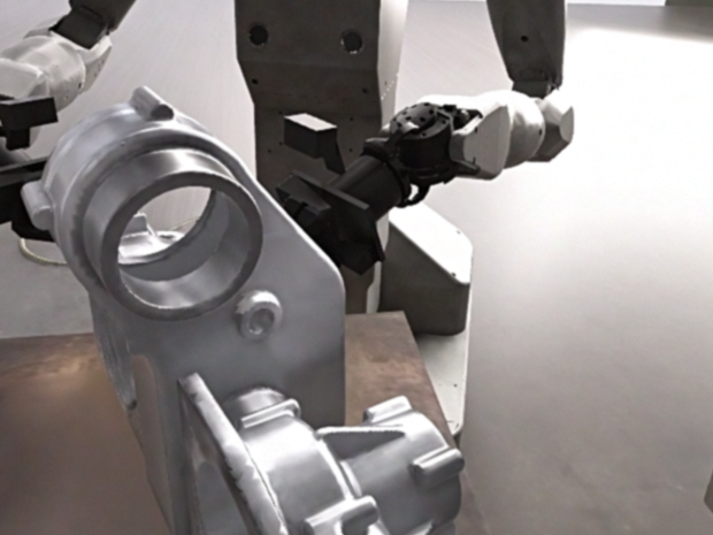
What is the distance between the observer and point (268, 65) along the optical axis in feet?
2.760

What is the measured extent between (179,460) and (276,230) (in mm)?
176

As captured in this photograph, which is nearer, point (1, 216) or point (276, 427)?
point (276, 427)

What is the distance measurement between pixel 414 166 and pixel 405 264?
57.0 centimetres

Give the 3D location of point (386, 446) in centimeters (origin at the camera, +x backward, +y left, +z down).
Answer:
(-44.6, -2.1, 11.6)

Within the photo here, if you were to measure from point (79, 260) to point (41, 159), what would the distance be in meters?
0.316

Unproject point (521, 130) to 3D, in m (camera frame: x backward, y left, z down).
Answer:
(-0.796, -0.202, -0.167)

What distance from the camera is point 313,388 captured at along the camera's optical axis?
1.748 feet

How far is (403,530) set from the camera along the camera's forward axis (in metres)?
0.433

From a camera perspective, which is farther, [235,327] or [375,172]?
[375,172]

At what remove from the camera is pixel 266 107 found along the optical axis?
928 mm

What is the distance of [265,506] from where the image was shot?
1.215 ft

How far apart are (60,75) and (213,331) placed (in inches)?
23.74

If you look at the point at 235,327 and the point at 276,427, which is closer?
the point at 276,427

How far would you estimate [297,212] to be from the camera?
57.9 centimetres

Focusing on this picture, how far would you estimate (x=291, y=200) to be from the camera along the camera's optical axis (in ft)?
1.921

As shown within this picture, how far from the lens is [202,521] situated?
0.474 meters

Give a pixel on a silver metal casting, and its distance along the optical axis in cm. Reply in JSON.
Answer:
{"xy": [255, 300], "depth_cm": 46.8}
